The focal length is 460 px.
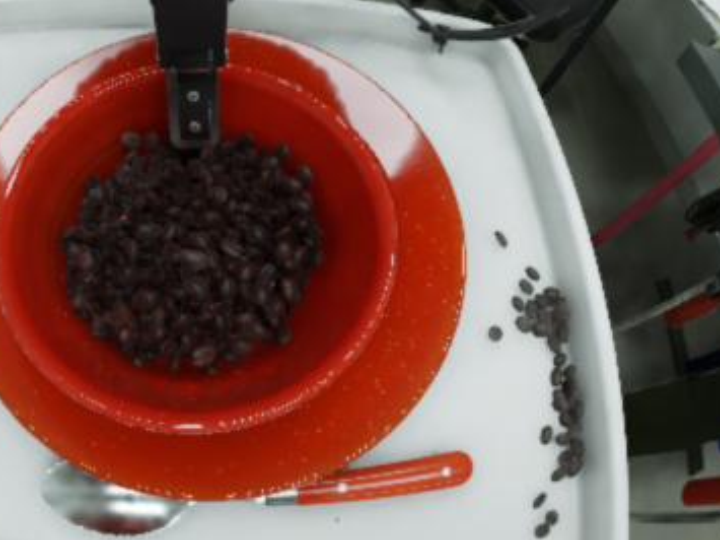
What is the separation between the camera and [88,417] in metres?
0.16

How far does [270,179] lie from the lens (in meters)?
0.21

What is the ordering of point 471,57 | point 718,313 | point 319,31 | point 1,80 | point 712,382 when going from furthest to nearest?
point 718,313 > point 712,382 > point 471,57 > point 319,31 > point 1,80

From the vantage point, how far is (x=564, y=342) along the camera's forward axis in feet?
0.84

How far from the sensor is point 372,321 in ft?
0.56

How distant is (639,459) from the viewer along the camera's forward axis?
111.0 cm

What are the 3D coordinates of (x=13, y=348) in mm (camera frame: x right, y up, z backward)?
(-144, -38, -155)

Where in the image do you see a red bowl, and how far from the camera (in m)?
[27, 305], 0.138 m

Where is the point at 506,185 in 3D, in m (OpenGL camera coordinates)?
(0.097, 0.052, -0.292)

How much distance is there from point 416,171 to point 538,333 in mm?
116

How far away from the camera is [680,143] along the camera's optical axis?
1542 mm

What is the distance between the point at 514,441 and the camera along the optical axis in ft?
0.76

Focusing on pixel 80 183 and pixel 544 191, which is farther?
pixel 544 191

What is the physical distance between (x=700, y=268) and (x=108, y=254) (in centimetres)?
193.6

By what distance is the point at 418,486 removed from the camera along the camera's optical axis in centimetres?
19.9

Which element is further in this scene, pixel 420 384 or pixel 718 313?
pixel 718 313

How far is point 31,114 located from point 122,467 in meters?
0.19

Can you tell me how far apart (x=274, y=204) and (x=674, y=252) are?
1720 mm
